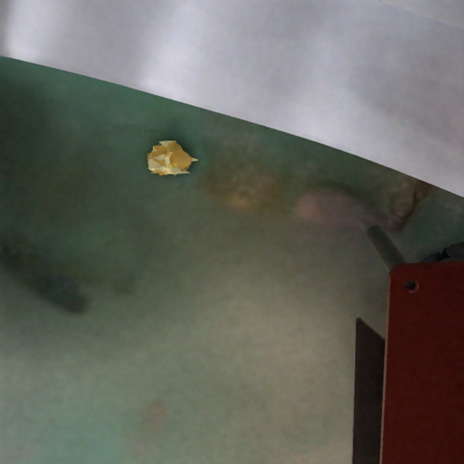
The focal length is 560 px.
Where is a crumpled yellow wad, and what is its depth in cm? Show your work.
Position in the image: (161, 161)
Edges: (147, 159), (191, 156)
Size in pixels = sqrt((191 - 147)^2 + (159 - 156)^2) = 44 px
Real size: about 5.4 cm
Depth = focal length * real size / size in pixels = 560 * 5.4 / 44 = 68.7 cm
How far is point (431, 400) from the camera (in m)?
0.531
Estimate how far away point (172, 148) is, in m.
0.680
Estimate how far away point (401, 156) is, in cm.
22.0
